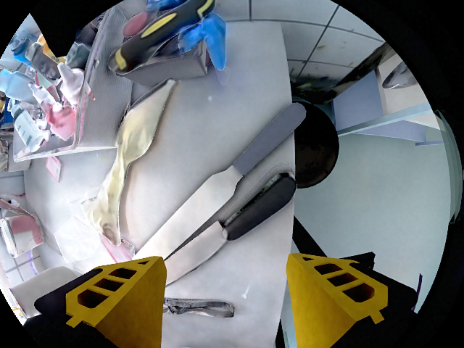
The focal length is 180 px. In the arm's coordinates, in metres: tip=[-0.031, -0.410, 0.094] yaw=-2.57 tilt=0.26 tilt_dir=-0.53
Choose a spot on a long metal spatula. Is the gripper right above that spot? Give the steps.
Long metal spatula: at (222, 188)
Where the gripper would land: (239, 201)
Offset right in the picture ~ -0.021 m
Offset up in the picture ~ 0.019 m
Picture right, in the arm's axes = (cos(yaw), sin(yaw)) = (cos(-2.57), sin(-2.57)) = (-0.841, -0.541)
Picture up, in the arm's axes = (-sin(yaw), cos(yaw)) = (0.541, -0.841)
Move = offset right * picture right + offset up * picture up = -0.021 * (-0.841, -0.541) + 0.019 * (0.541, -0.841) = (0.028, -0.005) m
New position = tip + move = (-0.031, -0.410) + (0.028, -0.005) = (-0.003, -0.415) m
Distance to move = sqrt(0.028**2 + (-0.005)**2) = 0.028 m
Lined up (within 0.02 m)? 0.028 >= 0.02, so no
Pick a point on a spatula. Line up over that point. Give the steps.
Spatula: at (281, 194)
Where the gripper would land: (239, 201)
Offset right in the picture ~ 0.054 m
Offset up in the picture ~ 0.012 m
Picture right, in the arm's axes = (cos(yaw), sin(yaw)) = (cos(-2.57), sin(-2.57)) = (-0.841, -0.541)
Picture up, in the arm's axes = (-sin(yaw), cos(yaw)) = (0.541, -0.841)
Move = offset right * picture right + offset up * picture up = 0.054 * (-0.841, -0.541) + 0.012 * (0.541, -0.841) = (-0.039, -0.039) m
New position = tip + move = (-0.031, -0.410) + (-0.039, -0.039) = (-0.070, -0.449) m
Distance to move = sqrt((-0.039)**2 + (-0.039)**2) = 0.055 m
Lined up before the move (within 0.02 m)? 0.055 >= 0.02, so no
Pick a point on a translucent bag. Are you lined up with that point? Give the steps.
Translucent bag: at (72, 241)
Where the gripper would land: (239, 201)
Offset right in the picture ~ -0.284 m
Offset up in the picture ~ -0.074 m
Picture right, in the arm's axes = (cos(yaw), sin(yaw)) = (cos(-2.57), sin(-2.57)) = (-0.841, -0.541)
Picture up, in the arm's axes = (-sin(yaw), cos(yaw)) = (0.541, -0.841)
Move = offset right * picture right + offset up * picture up = -0.284 * (-0.841, -0.541) + (-0.074) * (0.541, -0.841) = (0.199, 0.216) m
New position = tip + move = (-0.031, -0.410) + (0.199, 0.216) = (0.168, -0.194) m
Distance to move = sqrt(0.199**2 + 0.216**2) = 0.294 m
Lined up (within 0.02 m)? 0.294 >= 0.02, so no
